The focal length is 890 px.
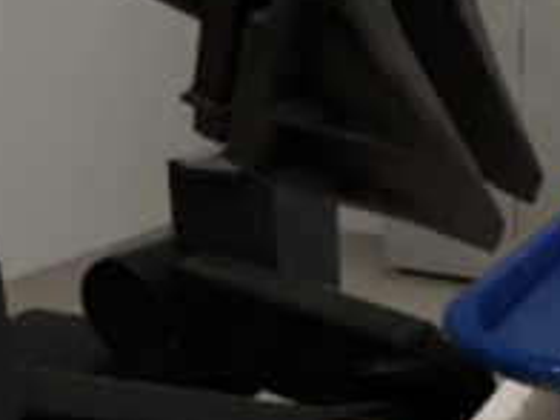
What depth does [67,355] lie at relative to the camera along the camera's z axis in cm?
119.1

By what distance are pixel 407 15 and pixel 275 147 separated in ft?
0.207

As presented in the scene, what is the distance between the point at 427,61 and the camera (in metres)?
0.302

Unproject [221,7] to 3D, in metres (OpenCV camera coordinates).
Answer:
(-0.015, -0.057, 0.269)

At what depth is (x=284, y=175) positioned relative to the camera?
0.930 feet

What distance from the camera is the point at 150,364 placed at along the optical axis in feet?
3.763

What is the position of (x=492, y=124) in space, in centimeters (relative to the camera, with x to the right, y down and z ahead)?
(7.1, -2.9, 29.6)

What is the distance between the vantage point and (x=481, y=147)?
302 millimetres

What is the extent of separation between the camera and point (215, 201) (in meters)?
1.070

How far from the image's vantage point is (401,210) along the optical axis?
27.9cm

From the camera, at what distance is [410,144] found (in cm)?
26.9

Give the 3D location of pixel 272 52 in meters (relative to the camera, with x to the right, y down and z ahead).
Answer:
(-0.001, -0.043, 0.259)

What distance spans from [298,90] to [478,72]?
6.0cm

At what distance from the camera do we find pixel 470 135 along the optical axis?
303 mm
